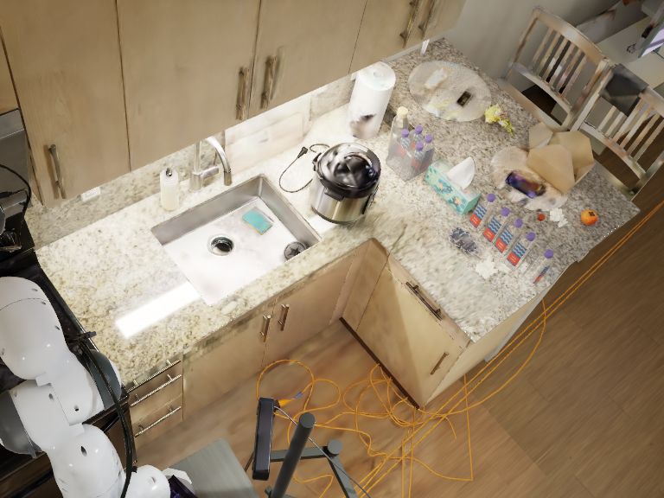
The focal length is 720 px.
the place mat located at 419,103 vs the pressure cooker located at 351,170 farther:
The place mat.
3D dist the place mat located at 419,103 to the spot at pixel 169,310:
4.6 feet.
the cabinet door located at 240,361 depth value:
9.7 feet.
